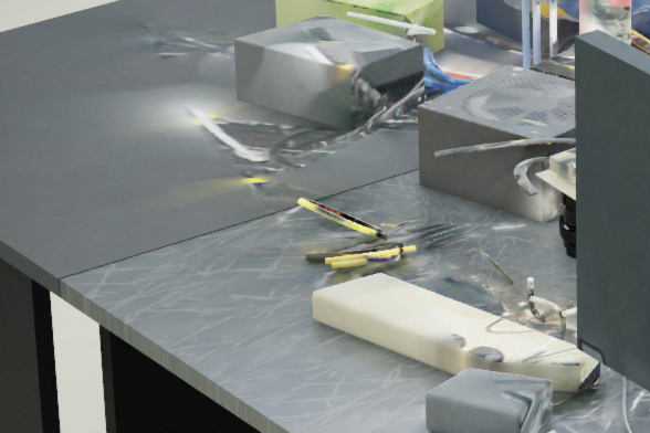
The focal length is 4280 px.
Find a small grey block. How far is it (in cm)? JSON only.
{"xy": [482, 407], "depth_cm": 379.3}
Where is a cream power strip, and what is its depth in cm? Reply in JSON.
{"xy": [364, 307], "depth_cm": 398.8}
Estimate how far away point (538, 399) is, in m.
3.813
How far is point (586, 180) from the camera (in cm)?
370.7
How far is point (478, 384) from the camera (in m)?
3.829
